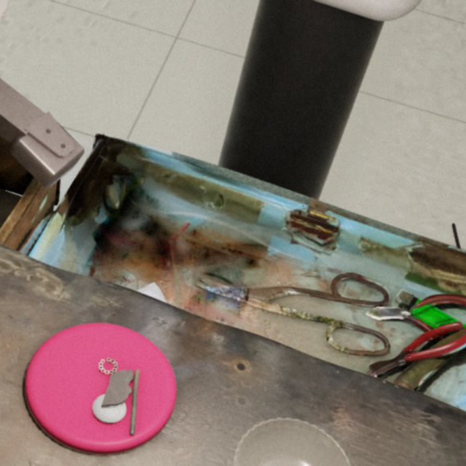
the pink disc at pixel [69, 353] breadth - 123 millimeters
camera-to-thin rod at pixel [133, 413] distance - 783 millimeters
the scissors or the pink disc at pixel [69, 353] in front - the pink disc
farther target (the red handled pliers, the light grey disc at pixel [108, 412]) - the red handled pliers
